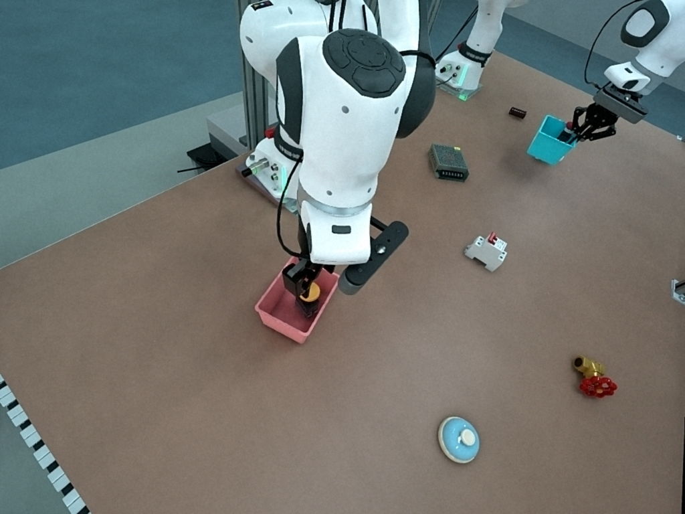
- I'd like to know the width of the grey metal power supply. Measure in inches.
- 4.6 in
- the white circuit breaker or the grey metal power supply nearer to camera
- the white circuit breaker
- How far from the camera would you say the blue box seen at <540, 150> is, in inches?
- 37.0 in
- For the log: distance between the blue box seen at <540, 150> and the white circuit breaker seen at <494, 251>, in inches?
- 17.6 in
